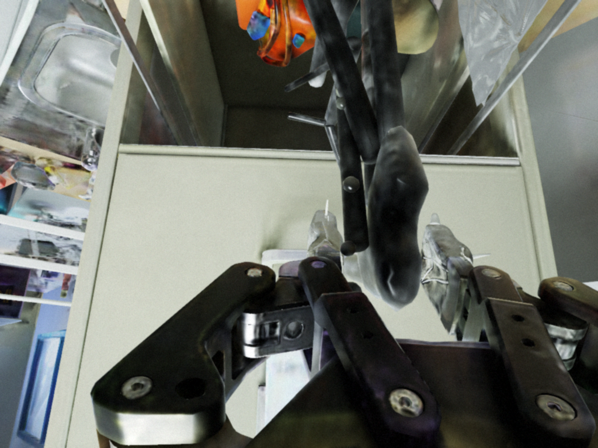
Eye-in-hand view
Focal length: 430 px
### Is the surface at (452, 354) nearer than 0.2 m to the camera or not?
yes

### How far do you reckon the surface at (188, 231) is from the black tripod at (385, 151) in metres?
0.247 m

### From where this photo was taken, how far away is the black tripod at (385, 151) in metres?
0.129 m

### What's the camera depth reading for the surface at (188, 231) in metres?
0.346 m

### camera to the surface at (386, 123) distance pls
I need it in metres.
0.145 m

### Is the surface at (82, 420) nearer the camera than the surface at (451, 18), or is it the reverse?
the surface at (82, 420)

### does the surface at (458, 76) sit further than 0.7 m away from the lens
no

